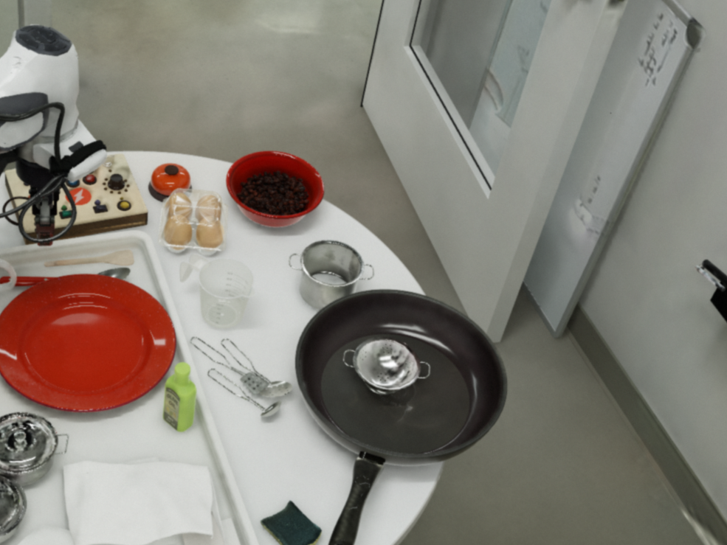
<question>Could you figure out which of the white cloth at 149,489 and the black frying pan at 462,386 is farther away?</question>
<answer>the black frying pan</answer>
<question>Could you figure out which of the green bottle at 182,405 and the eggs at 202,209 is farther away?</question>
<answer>the eggs</answer>
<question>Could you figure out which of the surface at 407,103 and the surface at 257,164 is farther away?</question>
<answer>the surface at 407,103</answer>
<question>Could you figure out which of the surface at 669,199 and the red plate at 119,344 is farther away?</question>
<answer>the surface at 669,199</answer>
